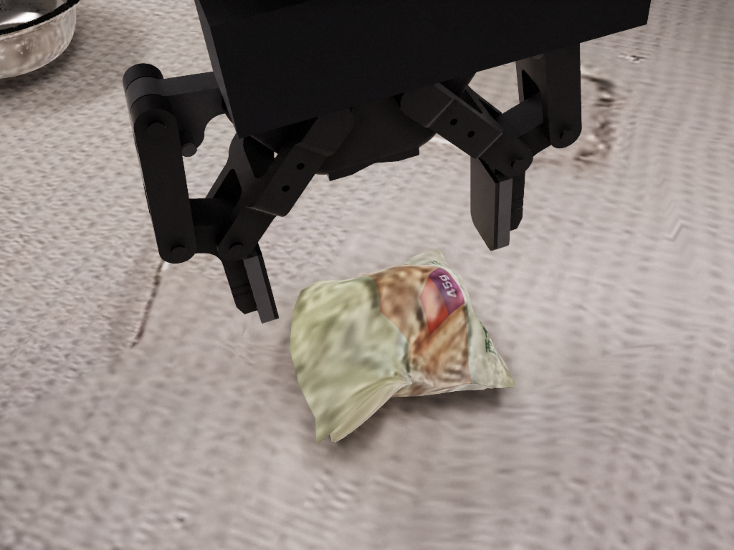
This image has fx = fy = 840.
Query: Depth reading at the light green snack bag located at x=367, y=364?
Result: ~32.6 centimeters
Query: What's the distance to the surface at x=368, y=66 from the camera position?
Result: ~16.4 centimeters
Query: please estimate depth for the surface at x=159, y=482
Result: ~32.1 centimeters
Query: The surface at x=513, y=117 and the light green snack bag located at x=367, y=364: distance?
Result: ~10.8 centimeters
Query: What is the distance between the camera and the surface at x=343, y=365?
Result: ~32.9 centimeters
Query: From the surface at x=368, y=66, how far is the surface at x=159, y=482?
Result: ~21.3 centimeters
